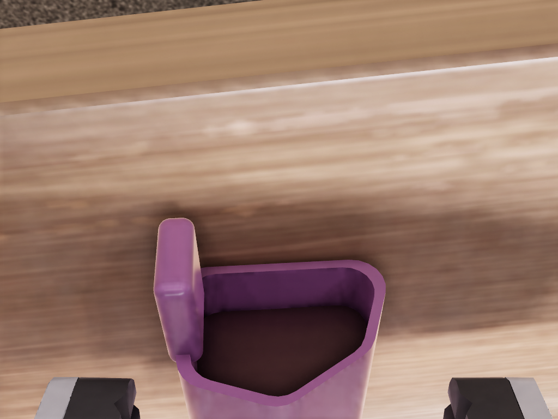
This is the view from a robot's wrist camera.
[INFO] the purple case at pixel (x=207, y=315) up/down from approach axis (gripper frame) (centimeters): up 1.0
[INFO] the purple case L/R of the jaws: left
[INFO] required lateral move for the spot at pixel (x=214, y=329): left
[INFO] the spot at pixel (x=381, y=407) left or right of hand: right
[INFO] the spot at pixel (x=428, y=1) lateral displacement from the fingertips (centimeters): right 2.2
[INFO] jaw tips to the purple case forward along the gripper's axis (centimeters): 1.1
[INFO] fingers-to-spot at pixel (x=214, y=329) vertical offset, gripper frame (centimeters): up 1.0
